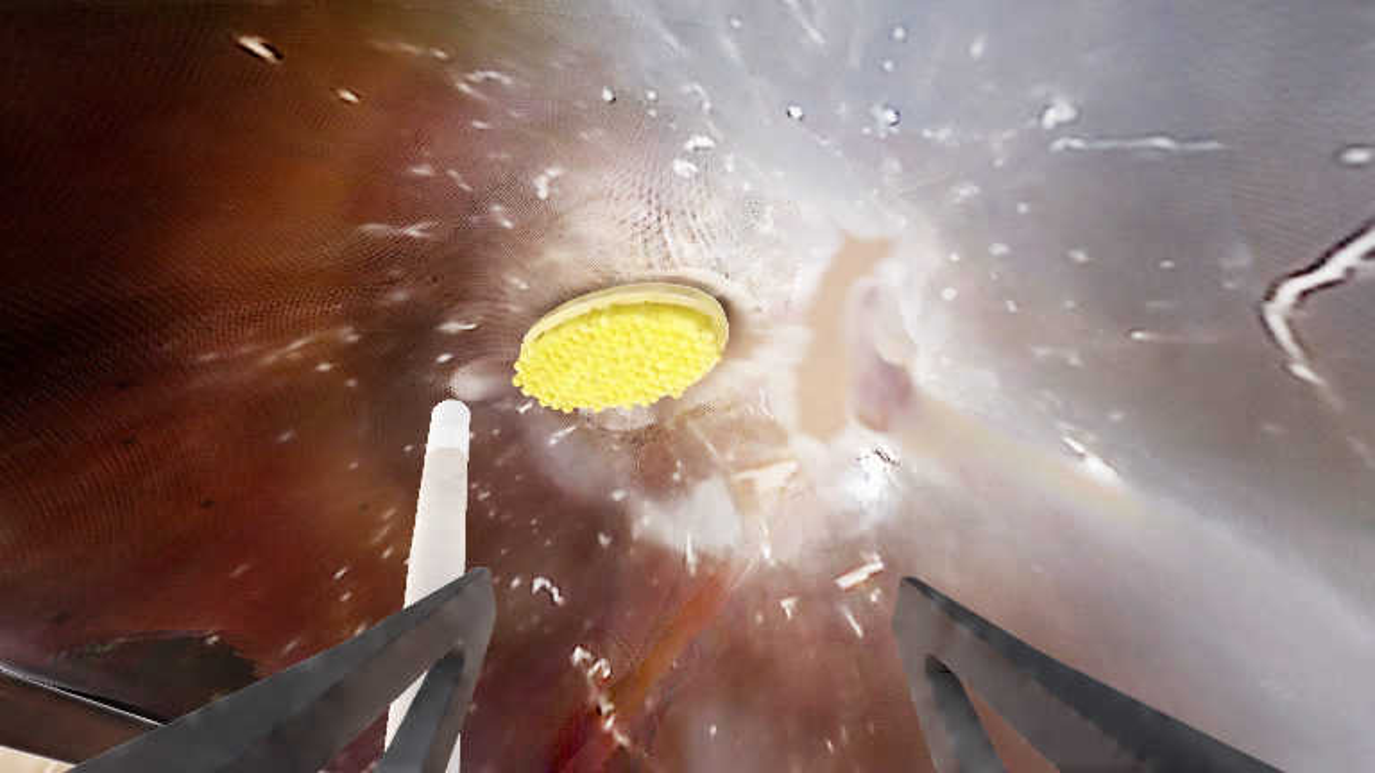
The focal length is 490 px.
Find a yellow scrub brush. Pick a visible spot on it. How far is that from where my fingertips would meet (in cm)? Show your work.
Where the fingertips would meet: at (694, 595), depth ≈ 10.9 cm
Yellow scrub brush: at (632, 322), depth ≈ 25.2 cm
Forward = object depth − fingertip depth = 25.2 − 10.9 = 14.3 cm
Right of the fingertips ≈ -3.0 cm
Down from the fingertips ≈ -7.9 cm
Straight-line distance = √(forward² + right² + down²) = √(14.3² + (-3.0)² + (-7.9)²) = 16.6 cm
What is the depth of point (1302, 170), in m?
0.095
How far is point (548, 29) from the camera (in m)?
0.158
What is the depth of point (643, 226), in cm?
25.1
